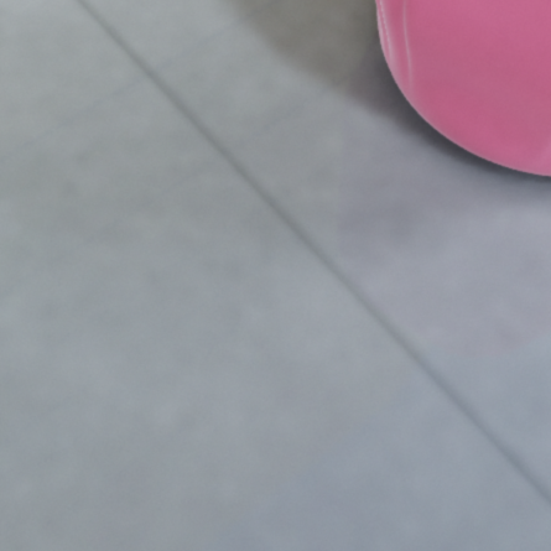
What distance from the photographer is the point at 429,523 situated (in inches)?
6.33

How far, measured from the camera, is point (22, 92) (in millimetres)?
196

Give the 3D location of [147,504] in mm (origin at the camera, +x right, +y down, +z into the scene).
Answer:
(-21, 37, 162)

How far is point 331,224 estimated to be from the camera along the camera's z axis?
0.602 feet

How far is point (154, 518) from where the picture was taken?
6.33 inches

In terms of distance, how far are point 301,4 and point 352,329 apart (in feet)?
0.257

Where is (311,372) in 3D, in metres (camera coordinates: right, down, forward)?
(0.006, 0.017, 0.171)

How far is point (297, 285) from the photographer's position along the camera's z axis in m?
0.178

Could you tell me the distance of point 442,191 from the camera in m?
0.186

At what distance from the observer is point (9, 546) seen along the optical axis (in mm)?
159

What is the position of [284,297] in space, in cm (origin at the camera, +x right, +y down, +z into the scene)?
(0.2, 0.4, 17.7)

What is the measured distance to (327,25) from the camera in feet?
0.669

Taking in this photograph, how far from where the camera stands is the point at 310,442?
0.545 feet
